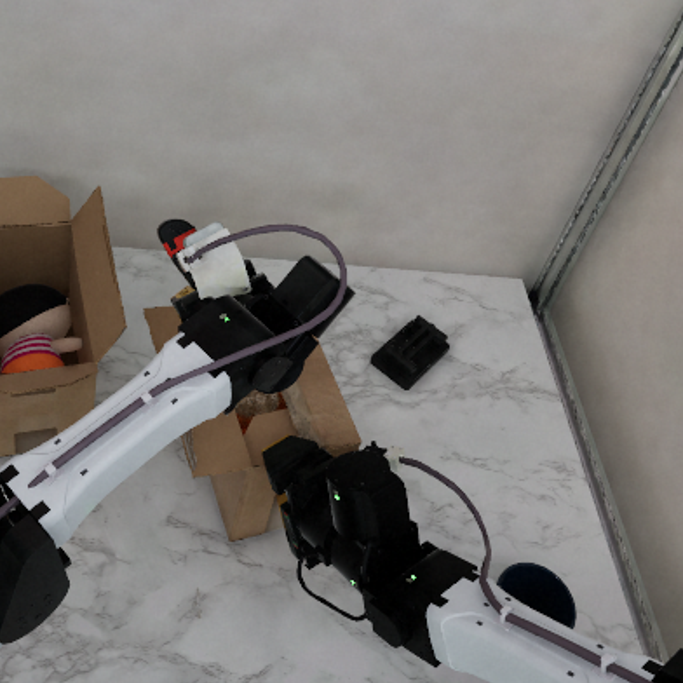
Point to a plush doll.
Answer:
[20,319]

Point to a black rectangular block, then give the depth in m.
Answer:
(403, 349), 1.307 m

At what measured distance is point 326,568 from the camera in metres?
1.108

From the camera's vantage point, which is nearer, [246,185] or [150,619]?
[150,619]

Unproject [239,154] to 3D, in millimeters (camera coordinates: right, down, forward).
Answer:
(-143, -262, 1237)

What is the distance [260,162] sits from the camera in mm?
1254

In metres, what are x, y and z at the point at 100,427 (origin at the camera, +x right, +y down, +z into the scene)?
(-0.184, 0.063, 0.696)

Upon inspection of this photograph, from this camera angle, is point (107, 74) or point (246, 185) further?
point (246, 185)

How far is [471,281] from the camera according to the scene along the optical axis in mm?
1466

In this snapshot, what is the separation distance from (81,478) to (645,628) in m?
0.812

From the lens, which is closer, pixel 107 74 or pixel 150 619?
pixel 150 619

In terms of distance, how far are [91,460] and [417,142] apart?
28.84 inches

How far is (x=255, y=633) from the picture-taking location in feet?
3.422

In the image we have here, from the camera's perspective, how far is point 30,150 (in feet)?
3.924

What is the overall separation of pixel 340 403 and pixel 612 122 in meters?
0.576

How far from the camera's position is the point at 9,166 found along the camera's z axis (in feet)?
3.982

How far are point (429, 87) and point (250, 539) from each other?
616 millimetres

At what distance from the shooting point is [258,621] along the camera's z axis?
1.052 m

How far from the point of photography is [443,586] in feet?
2.572
